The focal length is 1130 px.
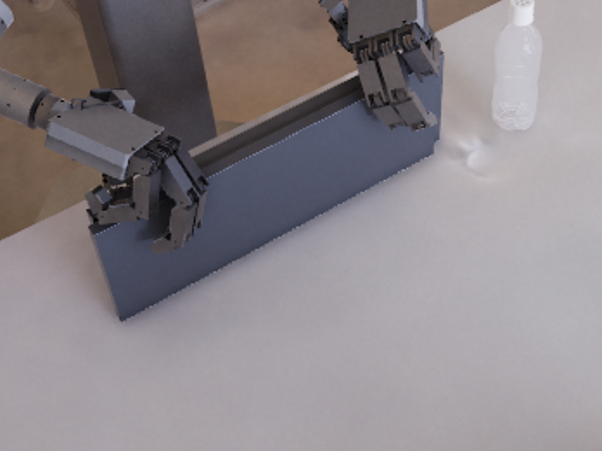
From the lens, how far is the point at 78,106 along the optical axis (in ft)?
4.263

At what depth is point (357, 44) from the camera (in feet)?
4.545

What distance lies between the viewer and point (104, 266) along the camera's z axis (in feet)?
4.402

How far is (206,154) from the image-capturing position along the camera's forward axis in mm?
1382

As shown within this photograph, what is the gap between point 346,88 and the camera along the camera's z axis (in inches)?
56.74

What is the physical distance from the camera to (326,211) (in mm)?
1526

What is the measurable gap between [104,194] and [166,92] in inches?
18.94

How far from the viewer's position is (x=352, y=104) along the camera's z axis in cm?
140.6

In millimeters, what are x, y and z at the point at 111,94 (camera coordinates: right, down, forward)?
(-225, -157, 1342)

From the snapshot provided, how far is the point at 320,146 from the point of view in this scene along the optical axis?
142.5 centimetres

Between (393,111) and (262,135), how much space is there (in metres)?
0.166

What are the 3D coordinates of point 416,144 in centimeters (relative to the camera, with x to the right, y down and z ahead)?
(15.8, -11.2, 154.3)
